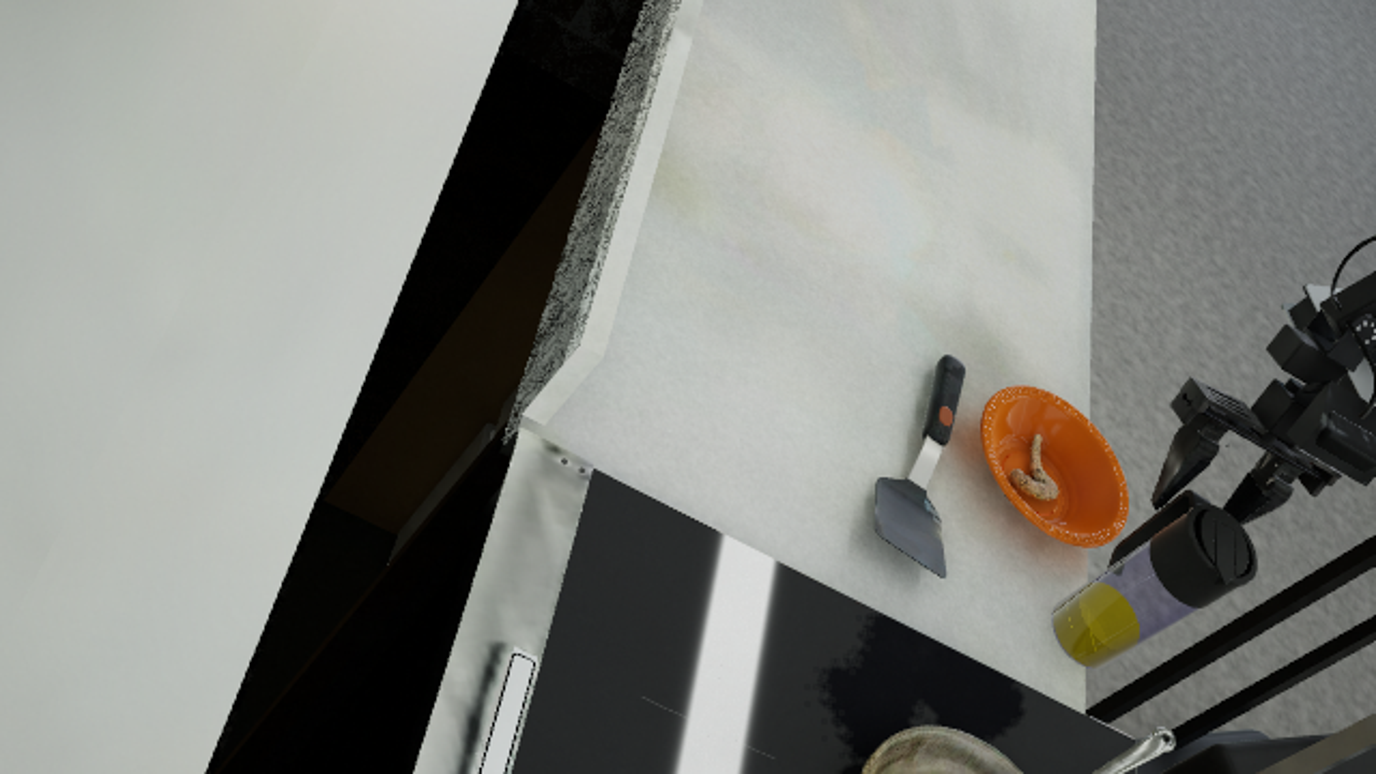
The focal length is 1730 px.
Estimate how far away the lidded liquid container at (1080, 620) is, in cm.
145.6
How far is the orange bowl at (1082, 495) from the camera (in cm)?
157.2
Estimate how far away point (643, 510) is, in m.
1.354
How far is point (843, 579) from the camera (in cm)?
142.9
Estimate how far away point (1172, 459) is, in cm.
144.9
